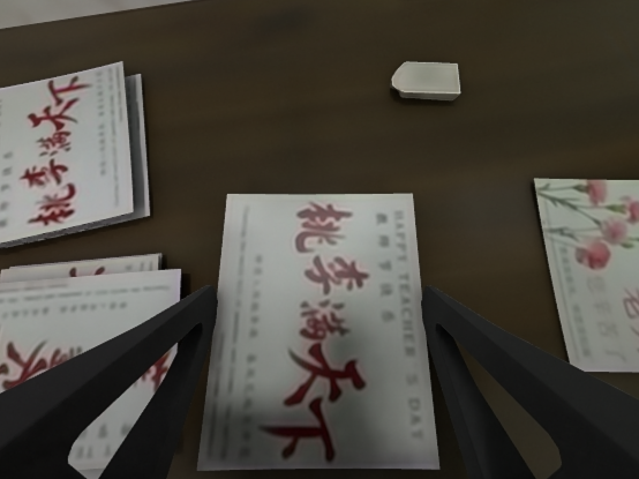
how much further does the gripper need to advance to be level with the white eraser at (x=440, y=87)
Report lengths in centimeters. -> Around 11.2 cm to go.
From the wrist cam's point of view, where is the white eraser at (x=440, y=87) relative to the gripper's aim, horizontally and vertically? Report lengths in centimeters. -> Slide 8.1 cm right and 8.0 cm up.
